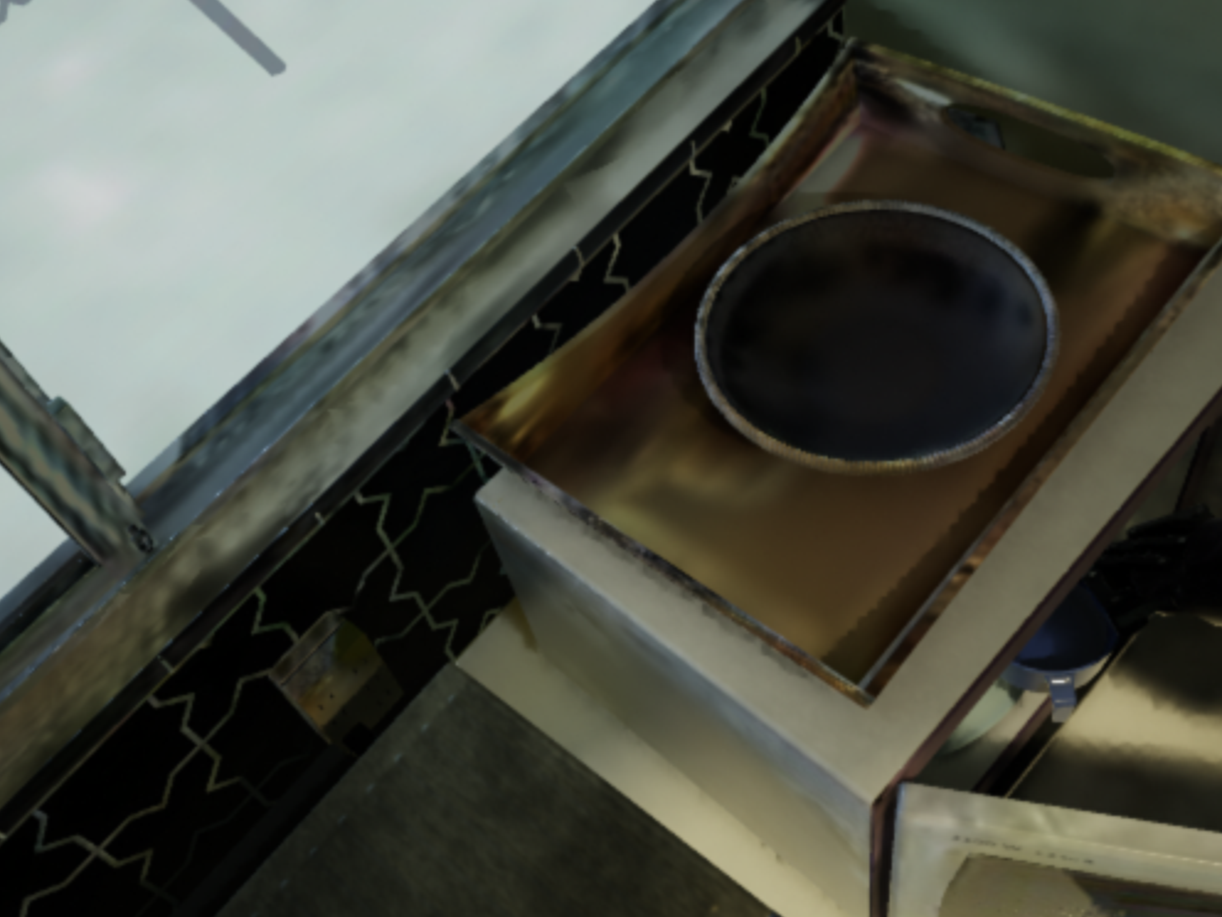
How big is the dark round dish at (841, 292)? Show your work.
True size ≈ 25.0 cm
Opposite edges: (695, 337), (1059, 337)
Size in pixels = 1059 − 695 = 364 px
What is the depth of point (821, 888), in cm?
101.2
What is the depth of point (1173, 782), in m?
1.03
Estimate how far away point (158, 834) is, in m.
1.01
